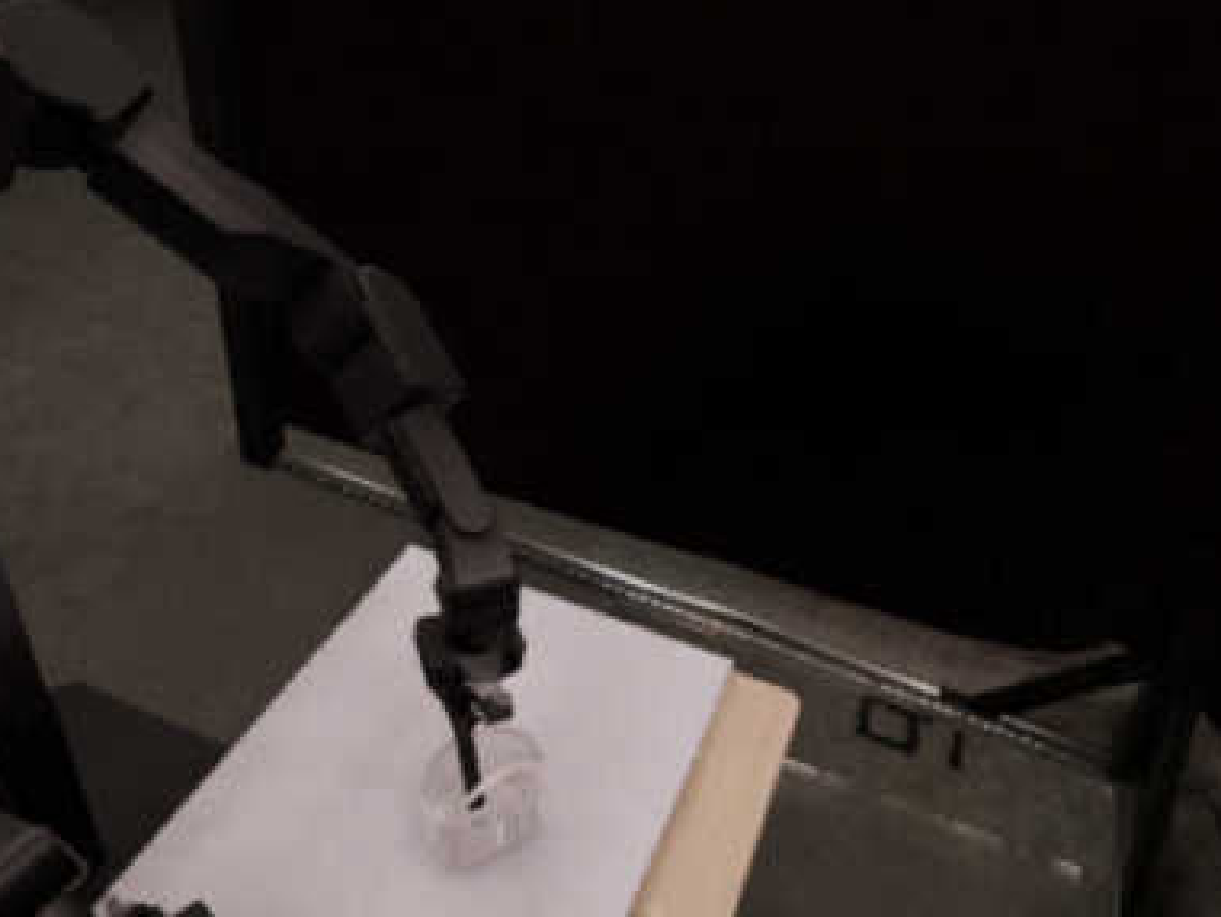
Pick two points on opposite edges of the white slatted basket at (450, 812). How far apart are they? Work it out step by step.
Actual size ≈ 14.4 cm
Opposite edges: (423, 820), (544, 759)
Apparent size = √((544 - 423)² + (820 - 759)²) = 136 px
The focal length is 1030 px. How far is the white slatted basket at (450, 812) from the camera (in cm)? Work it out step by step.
Distance from the camera = focal length · actual size / apparent size = 1030 · 14.4 / 136 = 109.1 cm
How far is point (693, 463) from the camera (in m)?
2.22
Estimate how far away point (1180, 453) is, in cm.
188.2
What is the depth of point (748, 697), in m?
1.37
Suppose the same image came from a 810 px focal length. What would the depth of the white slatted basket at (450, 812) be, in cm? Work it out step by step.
Distance from the camera = focal length · actual size / apparent size = 810 · 14.4 / 136 = 85.8 cm
